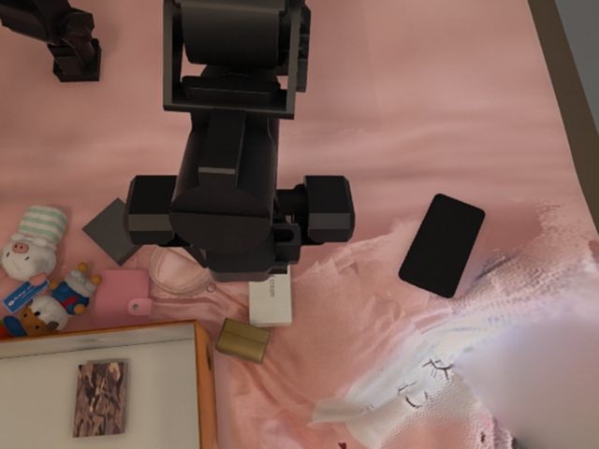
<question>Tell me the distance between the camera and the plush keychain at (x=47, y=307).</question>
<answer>60.5 centimeters.</answer>
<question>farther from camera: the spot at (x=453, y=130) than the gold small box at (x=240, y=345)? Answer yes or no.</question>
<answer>Yes.</answer>
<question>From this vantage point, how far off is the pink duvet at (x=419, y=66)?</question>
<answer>77.2 centimeters.</answer>
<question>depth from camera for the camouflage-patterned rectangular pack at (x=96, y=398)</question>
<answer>58.8 centimeters.</answer>
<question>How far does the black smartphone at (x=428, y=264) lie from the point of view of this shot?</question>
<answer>61.1 centimeters.</answer>
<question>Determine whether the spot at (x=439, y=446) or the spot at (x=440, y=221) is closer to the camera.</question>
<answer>The spot at (x=439, y=446).</answer>
